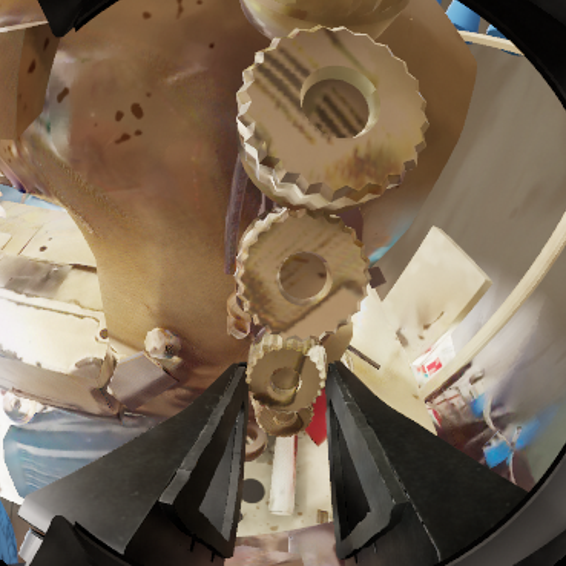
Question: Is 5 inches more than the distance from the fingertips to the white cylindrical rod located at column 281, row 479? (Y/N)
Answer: N

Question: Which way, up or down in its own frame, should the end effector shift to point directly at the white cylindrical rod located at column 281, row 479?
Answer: down

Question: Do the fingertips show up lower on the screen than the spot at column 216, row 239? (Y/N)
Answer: Y

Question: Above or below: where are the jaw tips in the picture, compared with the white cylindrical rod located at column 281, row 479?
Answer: above

